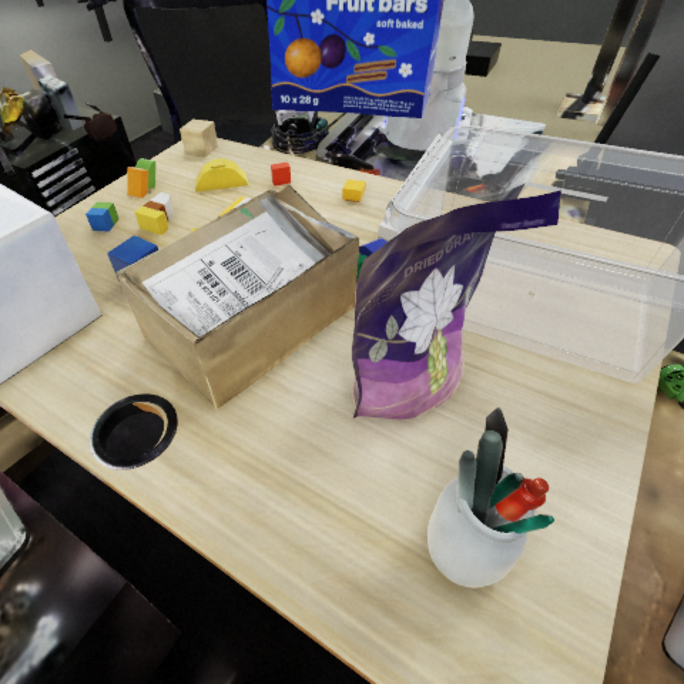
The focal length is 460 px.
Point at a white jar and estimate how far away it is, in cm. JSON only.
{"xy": [453, 555], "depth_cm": 34.1}
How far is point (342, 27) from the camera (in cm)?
48.9
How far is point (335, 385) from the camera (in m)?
0.525
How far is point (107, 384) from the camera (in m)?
0.552
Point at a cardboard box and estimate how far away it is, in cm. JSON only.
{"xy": [291, 275], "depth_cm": 55.0}
